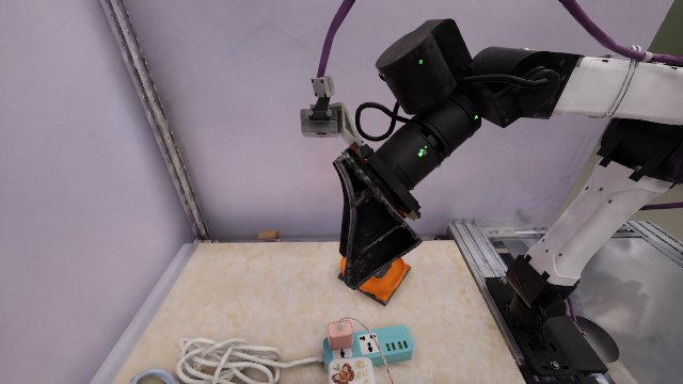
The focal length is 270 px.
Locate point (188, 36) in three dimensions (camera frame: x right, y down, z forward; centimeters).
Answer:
(-30.6, -31.0, 54.4)

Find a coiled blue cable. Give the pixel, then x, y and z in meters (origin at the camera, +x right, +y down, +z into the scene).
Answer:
(170, 379), at (-0.282, 0.308, 0.449)

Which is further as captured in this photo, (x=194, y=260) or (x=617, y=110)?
(x=194, y=260)

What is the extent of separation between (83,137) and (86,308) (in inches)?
11.57

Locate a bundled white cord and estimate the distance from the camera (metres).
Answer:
[187,367], 0.434 metres

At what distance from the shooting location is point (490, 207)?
77.6 cm

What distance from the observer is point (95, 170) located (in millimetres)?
487

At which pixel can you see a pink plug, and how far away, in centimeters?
[342,334], 45.9 centimeters

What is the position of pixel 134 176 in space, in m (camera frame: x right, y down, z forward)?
(-0.440, -0.033, 0.580)

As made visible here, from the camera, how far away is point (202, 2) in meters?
0.513

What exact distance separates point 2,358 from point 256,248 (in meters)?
0.443

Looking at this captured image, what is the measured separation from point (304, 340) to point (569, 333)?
0.501 metres

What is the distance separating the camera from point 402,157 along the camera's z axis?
266mm

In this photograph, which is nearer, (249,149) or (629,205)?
(629,205)

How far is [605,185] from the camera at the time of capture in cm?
37.3

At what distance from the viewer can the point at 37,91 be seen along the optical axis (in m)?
0.396

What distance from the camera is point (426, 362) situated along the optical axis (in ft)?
1.606

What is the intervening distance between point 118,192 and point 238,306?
0.332 m

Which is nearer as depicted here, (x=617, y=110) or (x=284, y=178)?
(x=617, y=110)

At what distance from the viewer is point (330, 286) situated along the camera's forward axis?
62.9 cm
